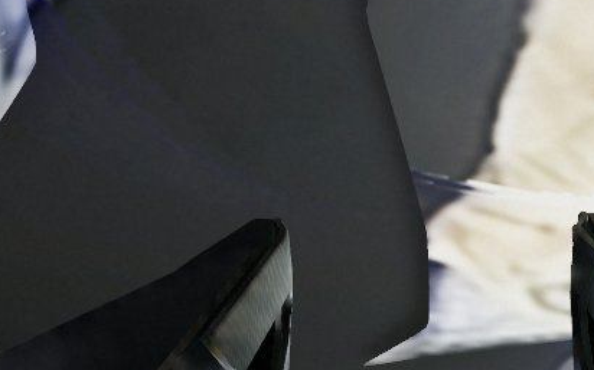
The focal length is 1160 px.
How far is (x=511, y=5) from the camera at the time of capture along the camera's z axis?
0.264m

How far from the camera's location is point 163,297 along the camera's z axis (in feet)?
0.423

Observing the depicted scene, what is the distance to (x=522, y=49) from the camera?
27.1cm

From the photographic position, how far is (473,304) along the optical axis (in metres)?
0.329

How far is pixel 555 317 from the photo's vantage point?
12.92 inches

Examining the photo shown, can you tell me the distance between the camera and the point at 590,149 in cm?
28.6

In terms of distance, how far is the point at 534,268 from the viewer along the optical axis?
0.316 meters

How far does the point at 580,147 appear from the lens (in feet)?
0.939

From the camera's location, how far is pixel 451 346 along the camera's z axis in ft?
1.125
